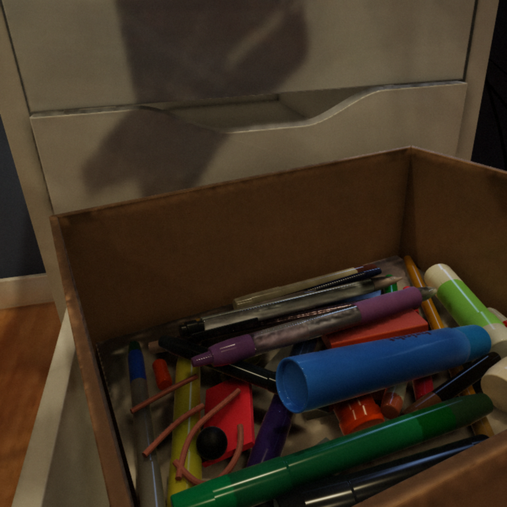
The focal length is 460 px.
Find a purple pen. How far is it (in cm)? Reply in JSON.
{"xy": [228, 354], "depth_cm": 20.8}
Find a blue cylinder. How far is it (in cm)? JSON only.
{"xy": [311, 385], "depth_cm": 16.1}
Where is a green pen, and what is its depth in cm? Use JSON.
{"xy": [317, 467], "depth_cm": 16.5}
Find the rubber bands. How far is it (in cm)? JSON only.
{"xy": [185, 474], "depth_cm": 17.0}
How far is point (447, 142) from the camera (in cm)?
37.7
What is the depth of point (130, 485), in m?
0.215
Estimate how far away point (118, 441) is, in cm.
23.8
